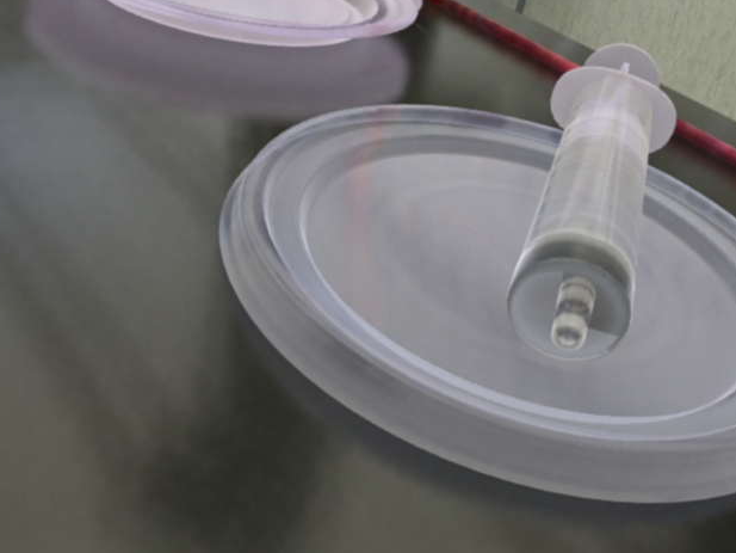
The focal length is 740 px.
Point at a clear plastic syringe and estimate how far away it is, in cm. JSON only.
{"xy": [623, 105], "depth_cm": 13.8}
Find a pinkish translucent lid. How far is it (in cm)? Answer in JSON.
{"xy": [319, 7], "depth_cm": 20.9}
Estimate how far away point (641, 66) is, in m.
0.166
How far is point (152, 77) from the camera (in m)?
0.151
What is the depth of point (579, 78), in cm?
15.3
